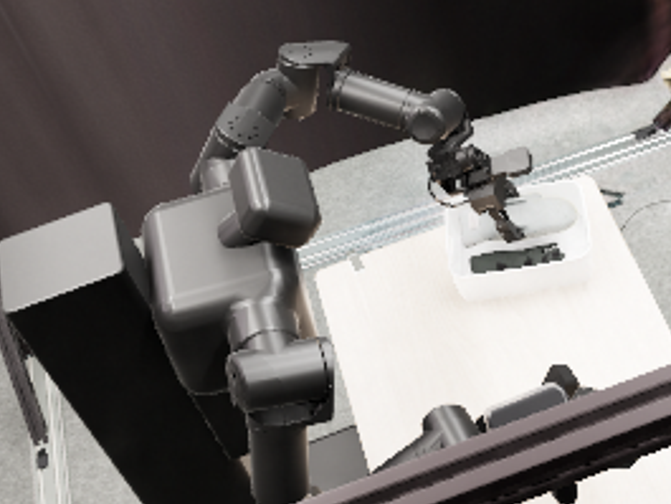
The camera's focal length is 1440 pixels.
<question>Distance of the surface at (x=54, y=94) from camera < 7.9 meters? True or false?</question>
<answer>true</answer>
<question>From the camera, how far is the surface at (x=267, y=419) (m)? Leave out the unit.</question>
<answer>2.07</answer>
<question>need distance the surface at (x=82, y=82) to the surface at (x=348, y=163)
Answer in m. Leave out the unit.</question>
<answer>0.76</answer>
